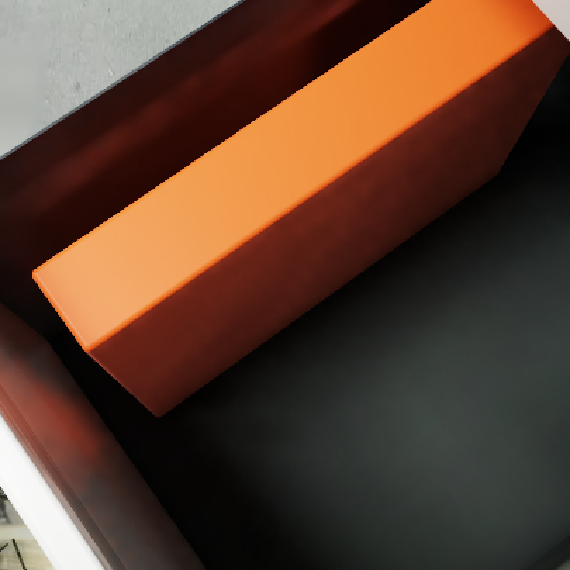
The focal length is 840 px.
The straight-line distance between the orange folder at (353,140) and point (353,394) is 23 cm.
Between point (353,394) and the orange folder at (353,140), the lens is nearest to the orange folder at (353,140).
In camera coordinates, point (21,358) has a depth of 41 cm.
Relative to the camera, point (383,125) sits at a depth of 39 cm.
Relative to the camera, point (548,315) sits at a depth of 58 cm.
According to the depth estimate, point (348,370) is 57 cm from the camera.
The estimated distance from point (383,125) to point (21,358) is 21 cm.
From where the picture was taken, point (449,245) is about 60 cm away.
